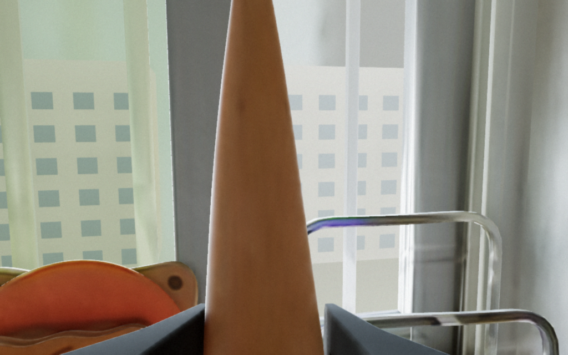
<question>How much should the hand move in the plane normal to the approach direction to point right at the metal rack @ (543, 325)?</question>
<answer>8.5 inches to the right; 5.3 inches down</answer>
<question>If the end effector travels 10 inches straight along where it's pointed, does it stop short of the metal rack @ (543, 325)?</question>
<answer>no</answer>
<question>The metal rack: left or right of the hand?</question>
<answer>right</answer>
